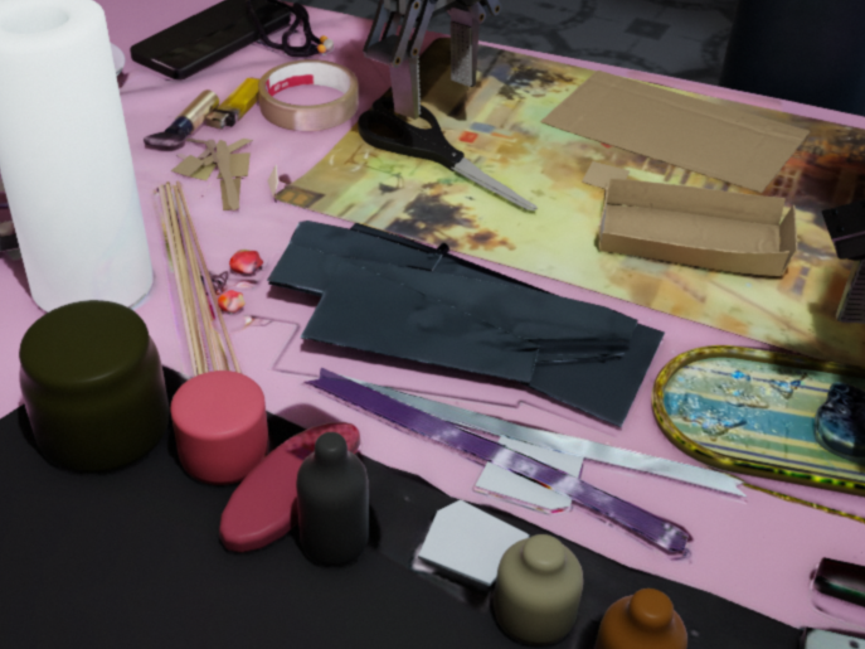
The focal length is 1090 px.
- measured depth of the small olive bottle at (545, 576): 0.567 m
- the dark bottle at (319, 490) width (real): 0.040 m
- the dark green jar at (100, 350) width, estimated: 0.085 m
- the small olive bottle at (545, 576) width, estimated: 0.045 m
- nearer of the dark card at (297, 262) and the dark blue ornament at (844, 410): the dark blue ornament
